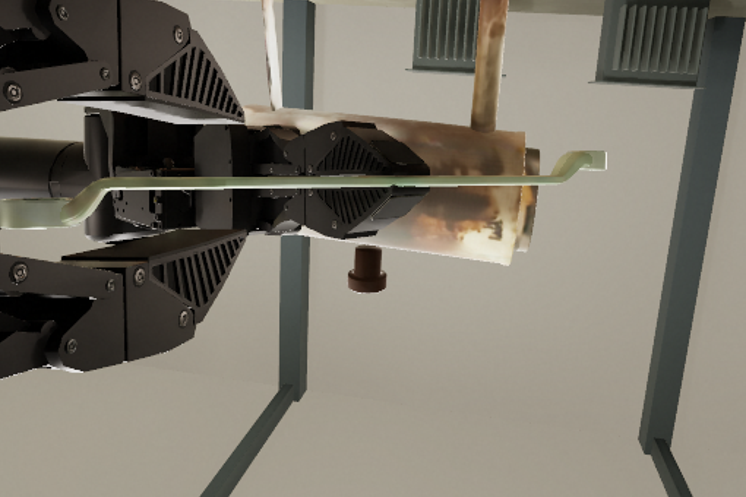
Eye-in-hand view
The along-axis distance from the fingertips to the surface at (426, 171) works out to 0.066 m.
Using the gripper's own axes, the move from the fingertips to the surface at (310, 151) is 0.015 m right, 0.014 m up and 0.092 m forward.
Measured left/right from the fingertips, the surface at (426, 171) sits 0.082 m right.
